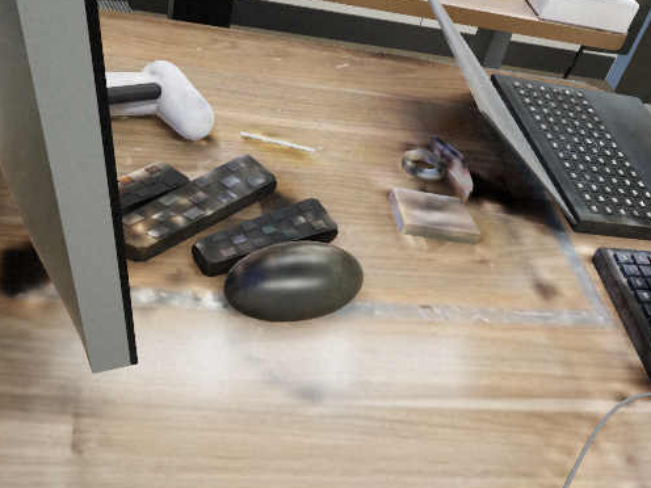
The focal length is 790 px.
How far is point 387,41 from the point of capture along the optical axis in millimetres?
2860

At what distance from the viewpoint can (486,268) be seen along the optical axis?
736mm

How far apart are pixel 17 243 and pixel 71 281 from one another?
0.902ft

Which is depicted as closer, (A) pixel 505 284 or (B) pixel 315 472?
(B) pixel 315 472

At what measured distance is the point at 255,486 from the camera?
51.1 cm

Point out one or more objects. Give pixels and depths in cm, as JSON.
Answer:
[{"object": "black laptop", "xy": [631, 171], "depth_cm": 90.5}, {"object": "black computer mouse", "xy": [319, 286], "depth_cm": 62.1}, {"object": "white box", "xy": [612, 13], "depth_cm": 105.9}, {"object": "remote control", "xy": [154, 227], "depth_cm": 65.1}]

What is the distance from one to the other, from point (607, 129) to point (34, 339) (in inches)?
28.23

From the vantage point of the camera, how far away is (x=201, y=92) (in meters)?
0.85

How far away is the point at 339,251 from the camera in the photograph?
652 mm

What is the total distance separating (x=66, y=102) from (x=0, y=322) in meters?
0.32

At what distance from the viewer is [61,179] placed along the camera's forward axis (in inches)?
12.82

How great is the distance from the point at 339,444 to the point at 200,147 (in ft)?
1.15

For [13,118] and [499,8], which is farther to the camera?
[499,8]

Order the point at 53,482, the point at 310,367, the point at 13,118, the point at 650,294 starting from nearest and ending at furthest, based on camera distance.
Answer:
the point at 13,118 < the point at 53,482 < the point at 310,367 < the point at 650,294

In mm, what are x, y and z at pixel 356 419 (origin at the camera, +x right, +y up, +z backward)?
(22, -126, -569)

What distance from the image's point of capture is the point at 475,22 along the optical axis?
1039 millimetres

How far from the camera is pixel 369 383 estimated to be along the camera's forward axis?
1.958 ft

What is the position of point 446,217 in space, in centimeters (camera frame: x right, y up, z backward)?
(11.7, 2.6, -75.8)
